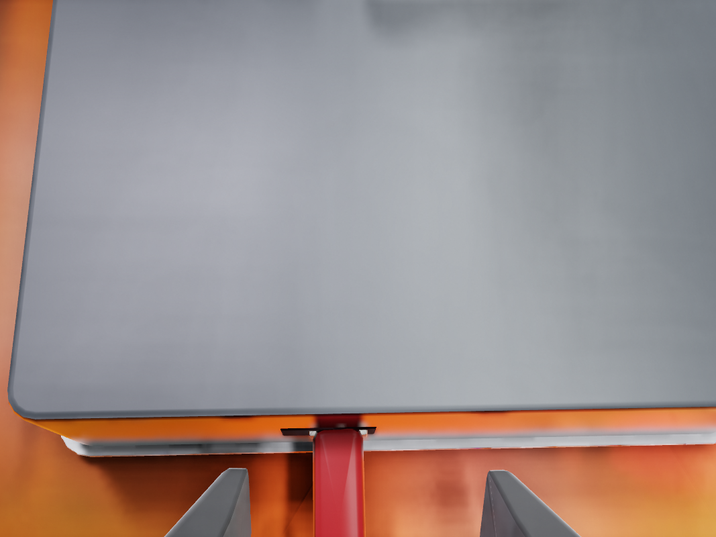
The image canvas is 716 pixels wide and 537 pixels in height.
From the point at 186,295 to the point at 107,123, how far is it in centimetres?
2.7

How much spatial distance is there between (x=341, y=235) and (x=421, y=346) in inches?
0.71

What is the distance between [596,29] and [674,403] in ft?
0.180

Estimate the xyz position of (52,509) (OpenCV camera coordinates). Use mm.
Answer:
(-47, 37, 124)

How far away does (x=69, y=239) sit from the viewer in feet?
0.346

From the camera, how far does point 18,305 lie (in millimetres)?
103

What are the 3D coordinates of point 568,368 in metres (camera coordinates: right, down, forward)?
(0.027, 0.013, 0.102)

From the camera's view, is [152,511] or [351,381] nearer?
[351,381]

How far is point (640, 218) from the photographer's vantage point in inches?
4.30

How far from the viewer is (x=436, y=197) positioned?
0.109 metres

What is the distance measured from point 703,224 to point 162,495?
8.8 cm

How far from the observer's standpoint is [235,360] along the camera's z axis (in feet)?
0.332

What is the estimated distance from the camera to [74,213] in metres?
0.107

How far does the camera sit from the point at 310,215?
0.108m

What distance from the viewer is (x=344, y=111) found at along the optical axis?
113 mm
